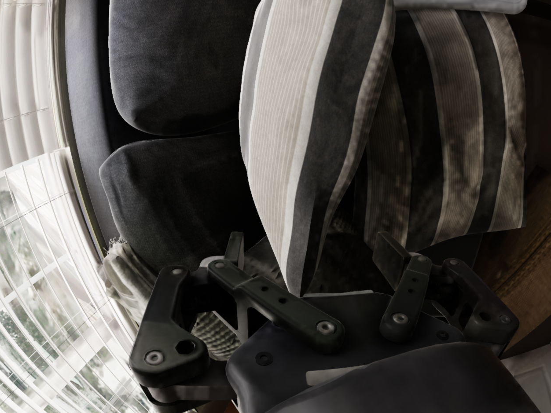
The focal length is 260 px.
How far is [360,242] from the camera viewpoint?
1.752 ft

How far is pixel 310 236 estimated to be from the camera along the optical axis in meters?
0.246

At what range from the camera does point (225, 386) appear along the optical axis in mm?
61

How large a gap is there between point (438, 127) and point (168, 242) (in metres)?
0.509

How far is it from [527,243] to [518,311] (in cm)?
26.7

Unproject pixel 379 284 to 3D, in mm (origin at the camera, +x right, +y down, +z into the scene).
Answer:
(224, 168, 510)

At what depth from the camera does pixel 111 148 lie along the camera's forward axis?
43.1 cm

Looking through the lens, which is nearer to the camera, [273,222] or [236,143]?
[273,222]

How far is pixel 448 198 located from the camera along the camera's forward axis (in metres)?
0.434

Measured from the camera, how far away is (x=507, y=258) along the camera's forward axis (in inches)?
27.93

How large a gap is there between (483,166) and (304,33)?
430 millimetres

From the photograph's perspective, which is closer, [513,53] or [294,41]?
[294,41]

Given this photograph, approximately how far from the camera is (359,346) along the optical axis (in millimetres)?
69

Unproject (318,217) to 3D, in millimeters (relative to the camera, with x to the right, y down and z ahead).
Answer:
(42, 10, 249)

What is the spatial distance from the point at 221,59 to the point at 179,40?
91 millimetres

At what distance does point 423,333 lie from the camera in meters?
0.071

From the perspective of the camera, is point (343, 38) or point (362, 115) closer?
point (343, 38)
